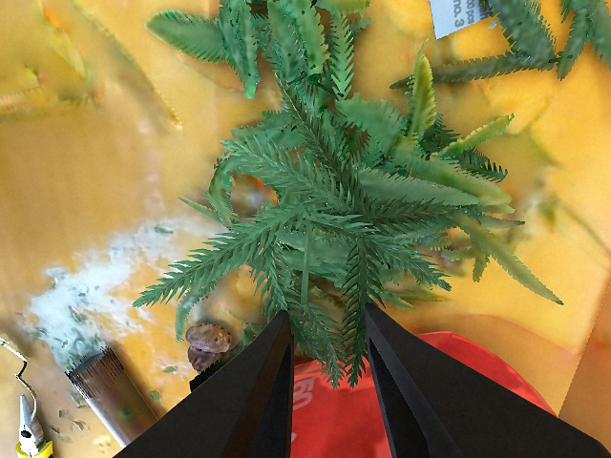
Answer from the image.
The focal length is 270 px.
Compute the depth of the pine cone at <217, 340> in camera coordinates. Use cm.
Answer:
22.4
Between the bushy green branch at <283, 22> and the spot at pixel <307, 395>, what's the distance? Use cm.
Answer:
21.8
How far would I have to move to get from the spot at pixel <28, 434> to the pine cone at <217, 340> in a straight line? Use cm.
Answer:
24.8
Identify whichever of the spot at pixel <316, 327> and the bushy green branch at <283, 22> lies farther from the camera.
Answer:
bushy green branch at <283, 22>
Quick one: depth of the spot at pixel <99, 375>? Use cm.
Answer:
23.2
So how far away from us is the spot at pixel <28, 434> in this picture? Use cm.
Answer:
27.8
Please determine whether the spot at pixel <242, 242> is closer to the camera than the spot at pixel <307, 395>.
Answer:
Yes
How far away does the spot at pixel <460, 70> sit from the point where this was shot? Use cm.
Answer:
16.7
